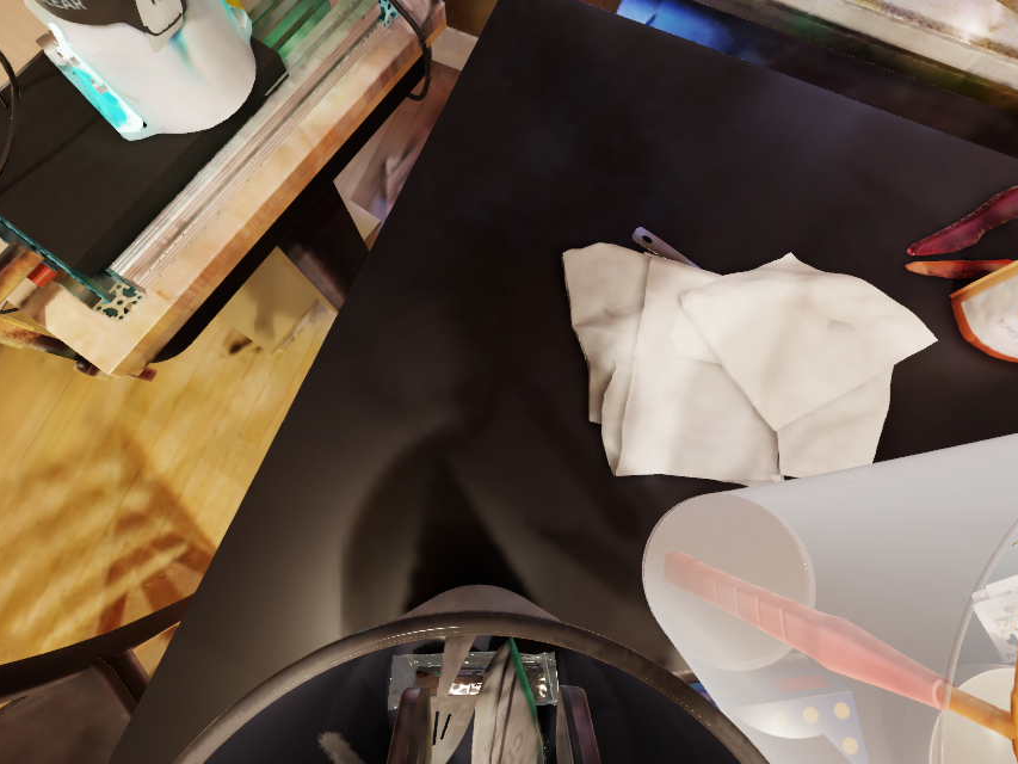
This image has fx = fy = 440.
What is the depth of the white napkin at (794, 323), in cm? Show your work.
Actual size ≈ 15.8 cm
Edge pixels: (763, 265), (835, 398)
Apparent size = √((835 − 763)² + (398 − 265)²) = 151 px
Depth = focal length × actual size / apparent size = 440 × 15.8 / 151 = 46.0 cm
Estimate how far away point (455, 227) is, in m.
0.496
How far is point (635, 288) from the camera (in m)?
0.472
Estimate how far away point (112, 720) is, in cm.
65.9
